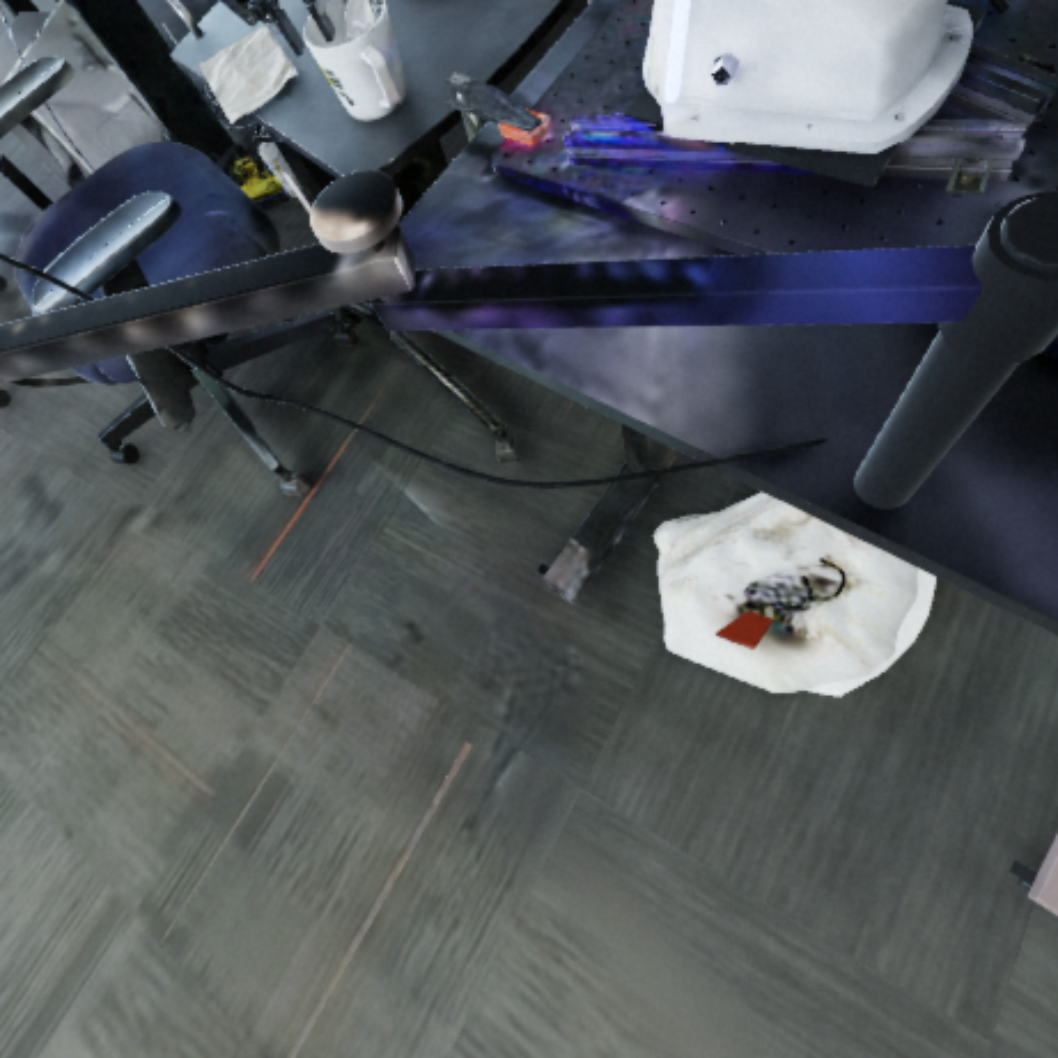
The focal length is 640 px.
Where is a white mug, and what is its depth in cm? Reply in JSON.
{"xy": [359, 79], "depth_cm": 69.4}
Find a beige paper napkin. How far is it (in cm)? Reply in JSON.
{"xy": [253, 69], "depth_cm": 84.0}
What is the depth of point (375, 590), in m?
1.302
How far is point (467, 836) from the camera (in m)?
1.085
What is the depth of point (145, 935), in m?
1.147
